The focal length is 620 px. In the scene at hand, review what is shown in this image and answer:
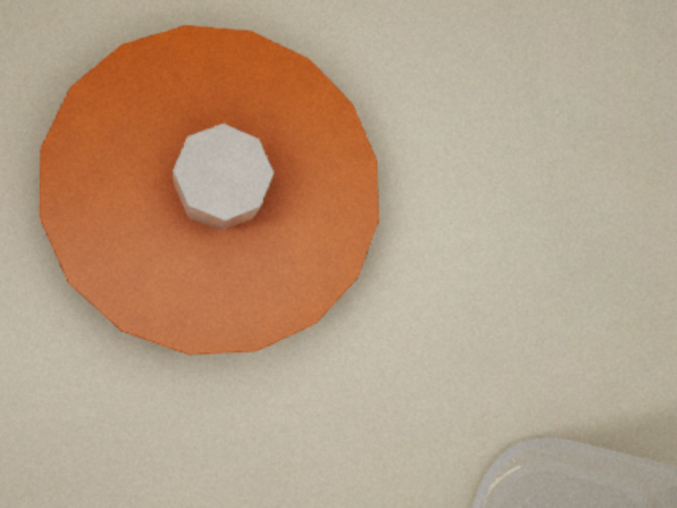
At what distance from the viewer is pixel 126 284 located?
5.16 inches

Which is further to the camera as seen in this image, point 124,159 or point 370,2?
point 370,2

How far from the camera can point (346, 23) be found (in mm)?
159

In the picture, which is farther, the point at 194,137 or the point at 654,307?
the point at 654,307

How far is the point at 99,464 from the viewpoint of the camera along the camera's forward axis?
0.136 m

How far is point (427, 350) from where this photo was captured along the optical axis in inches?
6.14

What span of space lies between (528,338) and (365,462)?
0.053 metres

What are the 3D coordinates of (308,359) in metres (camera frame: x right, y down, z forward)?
(-0.007, 0.025, 0.149)

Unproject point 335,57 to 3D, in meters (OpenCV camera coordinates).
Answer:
(-0.001, -0.049, 0.157)

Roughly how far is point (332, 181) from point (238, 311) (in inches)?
1.42

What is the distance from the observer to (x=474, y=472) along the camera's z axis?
15.6cm

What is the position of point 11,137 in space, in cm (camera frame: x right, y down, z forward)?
(-7.1, -2.5, 13.8)

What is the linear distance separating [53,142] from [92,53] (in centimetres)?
2.7

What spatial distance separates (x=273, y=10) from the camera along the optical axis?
15.5 cm

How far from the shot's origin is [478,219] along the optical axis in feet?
0.533

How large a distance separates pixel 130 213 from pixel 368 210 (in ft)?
0.170

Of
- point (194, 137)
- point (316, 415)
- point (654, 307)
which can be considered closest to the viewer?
point (194, 137)

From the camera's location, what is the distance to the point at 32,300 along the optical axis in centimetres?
13.6

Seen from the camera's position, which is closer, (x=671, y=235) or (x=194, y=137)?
(x=194, y=137)

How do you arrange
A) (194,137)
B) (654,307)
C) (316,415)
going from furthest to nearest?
(654,307)
(316,415)
(194,137)

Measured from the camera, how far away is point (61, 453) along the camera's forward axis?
135mm

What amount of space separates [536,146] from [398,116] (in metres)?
0.040
